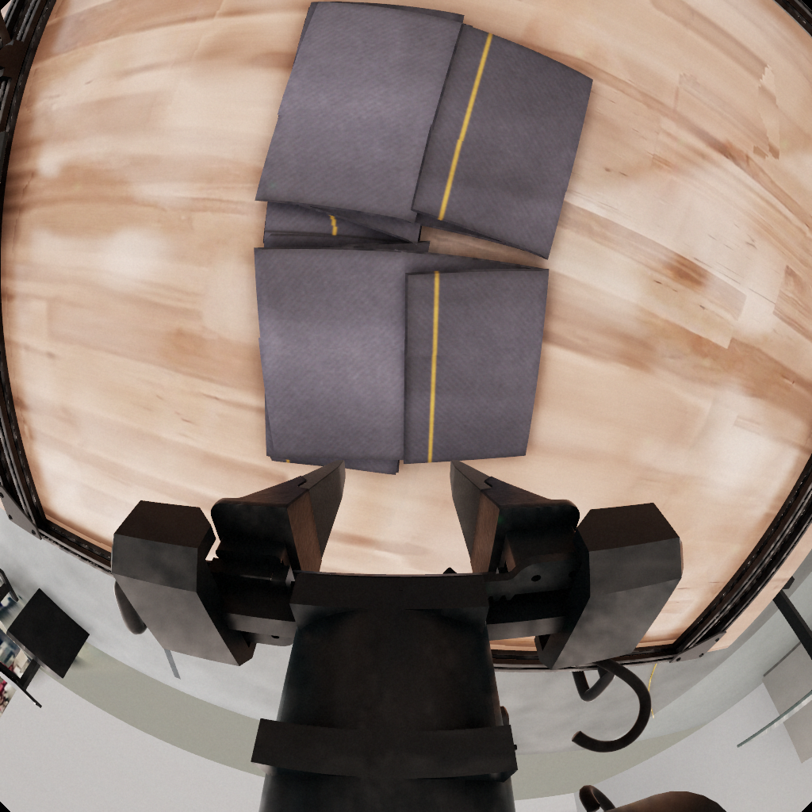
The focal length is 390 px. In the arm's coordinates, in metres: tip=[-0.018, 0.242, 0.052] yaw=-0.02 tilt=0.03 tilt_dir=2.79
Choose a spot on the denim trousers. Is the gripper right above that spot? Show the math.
Denim trousers: pixel (358, 83)
Going straight down, the gripper lands at: (401, 420)
Gap right in the picture ≈ -0.024 m
Gap up in the picture ≈ 0.197 m
Picture right, in the arm's axes = (cos(yaw), sin(yaw)) = (cos(-0.02), sin(-0.02)) = (1.000, -0.020)
Picture up, in the arm's axes = (-sin(yaw), cos(yaw)) = (0.020, 1.000)
Move = gap right × picture right + gap up × picture up = -0.024 × (1.000, -0.020) + 0.197 × (0.020, 1.000) = (-0.020, 0.197) m
New position = tip + move = (-0.018, 0.242) + (-0.020, 0.197) = (-0.038, 0.439) m
Distance to move = √((-0.020)² + 0.197²) = 0.198 m
Lined up (within 0.02 m)? 0.198 ≥ 0.02, so no
